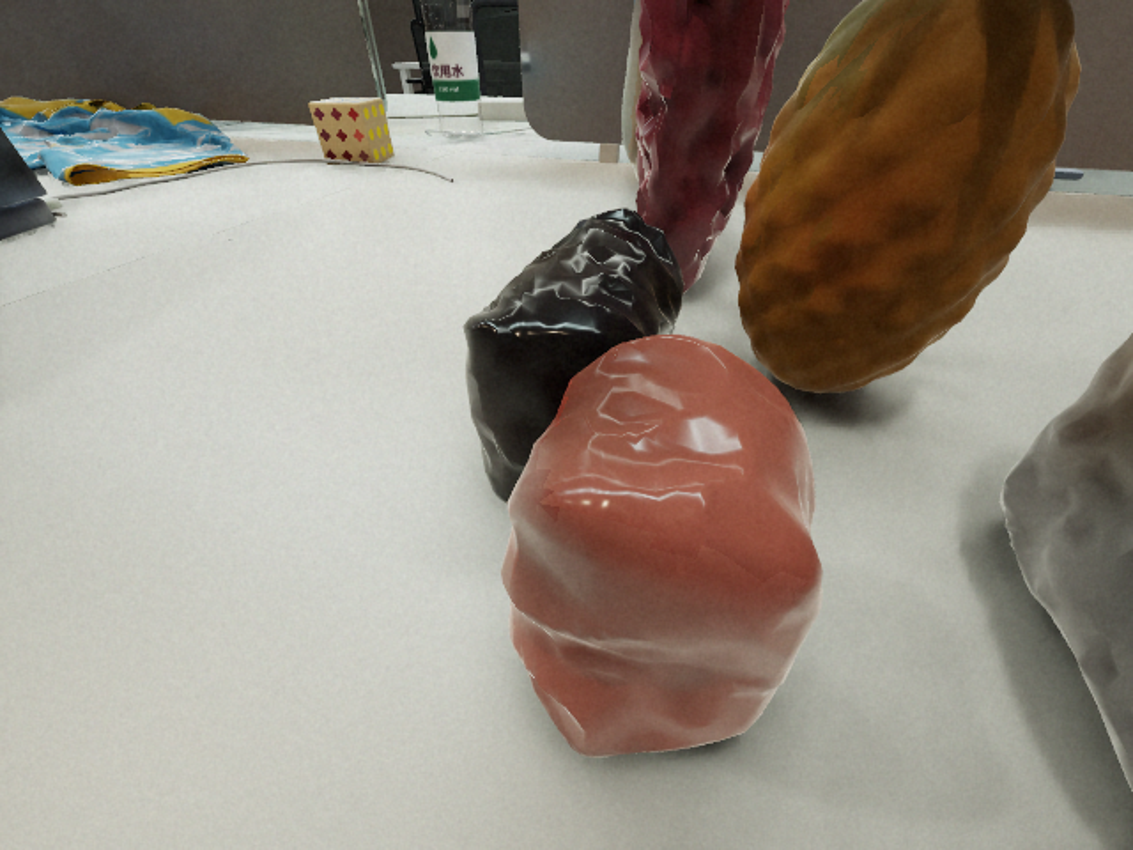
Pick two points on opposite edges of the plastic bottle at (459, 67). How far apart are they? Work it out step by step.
True size ≈ 6.3 cm
Opposite edges: (430, 72), (477, 65)
Size in pixels = √((477 − 430)² + (72 − 65)²) = 48 px
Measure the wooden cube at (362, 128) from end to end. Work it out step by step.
True size ≈ 7.7 cm
Opposite edges: (318, 138), (387, 123)
Size in pixels = √((387 − 318)² + (138 − 123)²) = 71 px
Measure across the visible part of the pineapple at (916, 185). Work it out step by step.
True size ≈ 7.1 cm
Opposite edges: (781, 110), (1019, 243)
Size in pixels = √((1019 − 781)² + (243 − 110)²) = 273 px
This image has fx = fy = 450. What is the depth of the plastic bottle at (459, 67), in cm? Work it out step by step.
Depth = focal length × true size ÷ size in pixels = 450 × 6.3 ÷ 48 = 59.1 cm
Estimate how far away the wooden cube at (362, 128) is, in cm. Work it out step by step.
Depth = focal length × true size ÷ size in pixels = 450 × 7.7 ÷ 71 = 48.8 cm
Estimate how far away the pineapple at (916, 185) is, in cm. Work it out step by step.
Depth = focal length × true size ÷ size in pixels = 450 × 7.1 ÷ 273 = 11.7 cm
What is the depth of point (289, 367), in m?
0.19
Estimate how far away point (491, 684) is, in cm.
9.7
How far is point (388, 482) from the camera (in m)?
0.14
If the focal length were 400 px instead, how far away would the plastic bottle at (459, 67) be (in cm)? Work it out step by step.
Depth = focal length × true size ÷ size in pixels = 400 × 6.3 ÷ 48 = 52.5 cm
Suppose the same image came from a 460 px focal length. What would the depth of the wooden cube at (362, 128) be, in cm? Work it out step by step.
Depth = focal length × true size ÷ size in pixels = 460 × 7.7 ÷ 71 = 49.9 cm
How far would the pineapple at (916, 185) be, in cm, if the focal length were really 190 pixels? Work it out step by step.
Depth = focal length × true size ÷ size in pixels = 190 × 7.1 ÷ 273 = 4.9 cm
